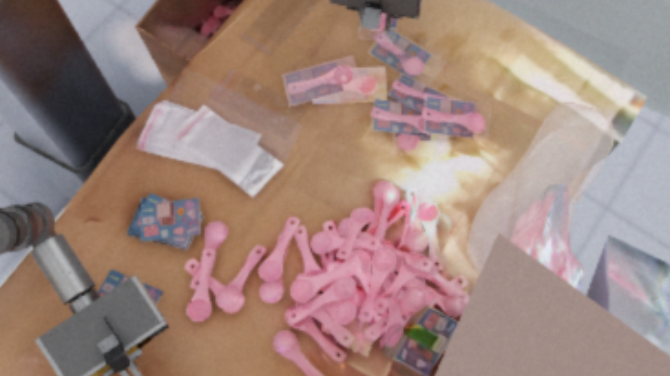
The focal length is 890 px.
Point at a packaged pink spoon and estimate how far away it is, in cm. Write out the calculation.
Position in the image: (327, 81)
Edge pixels: (284, 91), (357, 70)
Apparent size = √((357 − 284)² + (91 − 70)²) = 76 px
Physical size ≈ 13.0 cm
Distance from the camera = focal length × physical size ÷ apparent size = 890 × 13.0 ÷ 76 = 152.2 cm
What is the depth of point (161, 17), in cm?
221.0
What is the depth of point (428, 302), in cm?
138.7
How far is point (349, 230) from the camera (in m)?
1.414
